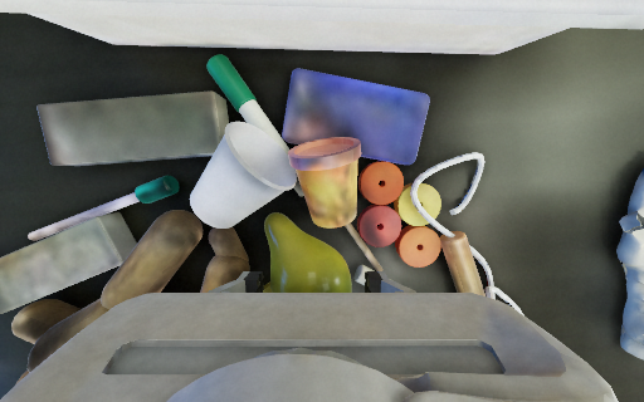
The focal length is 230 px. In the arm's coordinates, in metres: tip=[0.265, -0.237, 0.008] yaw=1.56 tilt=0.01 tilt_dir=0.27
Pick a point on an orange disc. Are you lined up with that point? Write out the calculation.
Orange disc: at (369, 175)
Where the gripper would land: (315, 264)
Offset right in the image ≈ 0.044 m
Offset up in the image ≈ 0.081 m
Image right, in the arm's axes = (cos(yaw), sin(yaw)) = (cos(1.56), sin(1.56)) = (0.011, 1.000)
Image up, in the arm's axes = (-sin(yaw), cos(yaw)) = (-1.000, 0.011)
Move = offset right × image right + offset up × image up = 0.044 × (0.011, 1.000) + 0.081 × (-1.000, 0.011) = (-0.081, 0.045) m
New position = tip + move = (0.265, -0.237) + (-0.081, 0.045) = (0.184, -0.192) m
Length of the move = √((-0.081)² + 0.045²) = 0.093 m
Lined up (within 0.02 m)? 0.093 ≥ 0.02, so no
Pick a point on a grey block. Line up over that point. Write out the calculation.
Grey block: at (49, 270)
Where the gripper would land: (315, 264)
Offset right in the image ≈ -0.213 m
Offset up in the image ≈ 0.005 m (measured in the arm's xy plane; from this camera angle, the point appears below the landing spot)
Image right, in the arm's axes = (cos(yaw), sin(yaw)) = (cos(1.56), sin(1.56)) = (0.011, 1.000)
Image up, in the arm's axes = (-sin(yaw), cos(yaw)) = (-1.000, 0.011)
Move = offset right × image right + offset up × image up = -0.213 × (0.011, 1.000) + 0.005 × (-1.000, 0.011) = (-0.007, -0.213) m
New position = tip + move = (0.265, -0.237) + (-0.007, -0.213) = (0.258, -0.450) m
Length of the move = √((-0.007)² + (-0.213)²) = 0.213 m
Lined up to begin with (within 0.02 m)? 0.213 ≥ 0.02, so no
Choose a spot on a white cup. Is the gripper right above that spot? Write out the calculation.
White cup: at (250, 160)
Where the gripper would land: (315, 264)
Offset right in the image ≈ -0.050 m
Offset up in the image ≈ 0.092 m
Image right, in the arm's axes = (cos(yaw), sin(yaw)) = (cos(1.56), sin(1.56)) = (0.011, 1.000)
Image up, in the arm's axes = (-sin(yaw), cos(yaw)) = (-1.000, 0.011)
Move = offset right × image right + offset up × image up = -0.050 × (0.011, 1.000) + 0.092 × (-1.000, 0.011) = (-0.093, -0.049) m
New position = tip + move = (0.265, -0.237) + (-0.093, -0.049) = (0.172, -0.286) m
Length of the move = √((-0.093)² + (-0.049)²) = 0.105 m
Lined up (within 0.02 m)? 0.105 ≥ 0.02, so no
